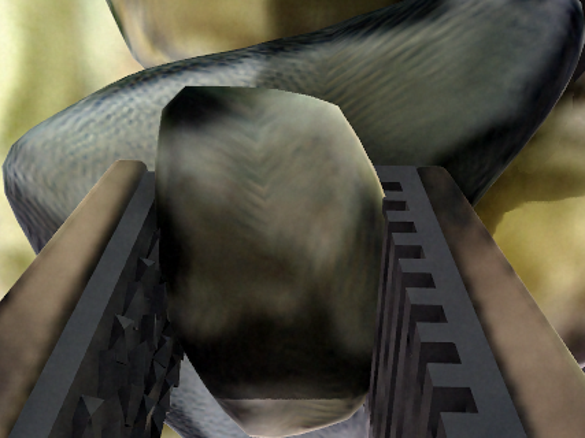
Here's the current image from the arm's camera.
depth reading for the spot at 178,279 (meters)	0.061
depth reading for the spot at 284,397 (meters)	0.067
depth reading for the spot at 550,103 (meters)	0.072
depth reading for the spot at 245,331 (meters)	0.063
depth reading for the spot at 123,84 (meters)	0.079
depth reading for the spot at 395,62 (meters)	0.072
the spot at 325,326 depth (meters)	0.062
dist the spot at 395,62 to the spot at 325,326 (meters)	0.029
